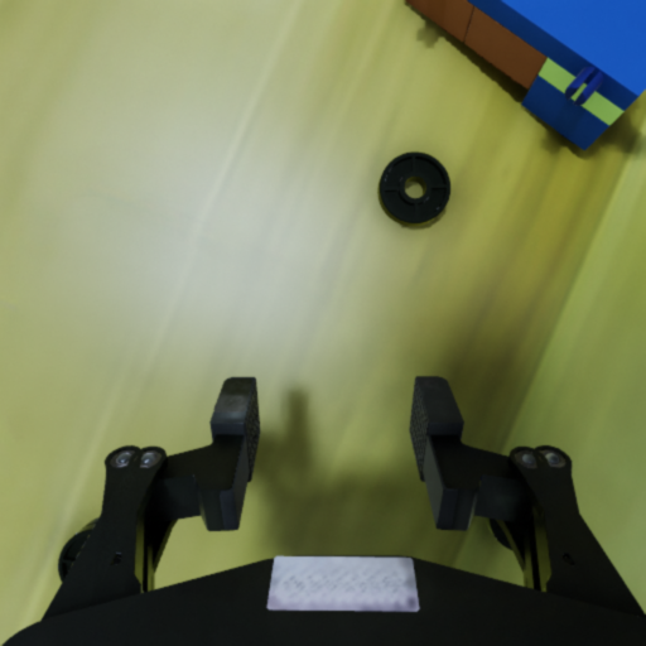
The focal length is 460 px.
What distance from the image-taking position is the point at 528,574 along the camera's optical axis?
0.086m

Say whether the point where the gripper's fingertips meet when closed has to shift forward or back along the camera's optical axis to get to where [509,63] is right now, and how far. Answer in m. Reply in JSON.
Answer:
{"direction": "forward", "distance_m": 0.049}

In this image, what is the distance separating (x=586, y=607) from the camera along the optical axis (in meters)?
0.063

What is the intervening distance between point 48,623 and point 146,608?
0.041 feet

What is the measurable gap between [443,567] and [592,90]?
14.8 cm

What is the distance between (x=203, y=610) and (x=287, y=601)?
0.011 meters

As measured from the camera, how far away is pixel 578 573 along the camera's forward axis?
0.233 ft

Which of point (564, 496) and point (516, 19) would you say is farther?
point (516, 19)

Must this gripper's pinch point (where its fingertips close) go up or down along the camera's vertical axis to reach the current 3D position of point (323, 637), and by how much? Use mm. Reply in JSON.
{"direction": "down", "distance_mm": 18}

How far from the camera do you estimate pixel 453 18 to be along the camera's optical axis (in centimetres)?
16.8

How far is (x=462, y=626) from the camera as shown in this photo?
2.39 inches

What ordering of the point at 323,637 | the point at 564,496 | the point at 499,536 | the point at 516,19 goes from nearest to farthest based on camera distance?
the point at 323,637
the point at 564,496
the point at 516,19
the point at 499,536

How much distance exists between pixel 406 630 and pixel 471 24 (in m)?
0.184

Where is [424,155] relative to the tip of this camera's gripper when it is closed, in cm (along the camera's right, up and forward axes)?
(3.5, 8.5, 5.5)

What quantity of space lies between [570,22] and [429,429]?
136mm

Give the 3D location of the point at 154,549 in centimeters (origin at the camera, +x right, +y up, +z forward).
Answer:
(-3.3, -4.5, 9.1)

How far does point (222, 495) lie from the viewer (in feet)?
0.294

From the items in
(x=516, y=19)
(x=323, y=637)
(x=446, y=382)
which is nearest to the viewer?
(x=323, y=637)

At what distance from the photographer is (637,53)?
0.142 metres

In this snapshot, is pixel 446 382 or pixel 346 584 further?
pixel 446 382

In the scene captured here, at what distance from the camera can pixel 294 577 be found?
0.218 ft

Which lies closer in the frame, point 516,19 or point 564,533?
point 564,533

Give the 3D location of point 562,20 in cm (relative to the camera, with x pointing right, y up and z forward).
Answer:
(7.5, 9.4, 14.5)

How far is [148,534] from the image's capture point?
0.294 ft

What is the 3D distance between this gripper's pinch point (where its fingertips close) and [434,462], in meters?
0.031

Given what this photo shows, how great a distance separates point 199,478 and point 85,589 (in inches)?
1.05

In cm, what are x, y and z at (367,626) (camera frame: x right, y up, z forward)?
(0.6, -4.0, 6.1)
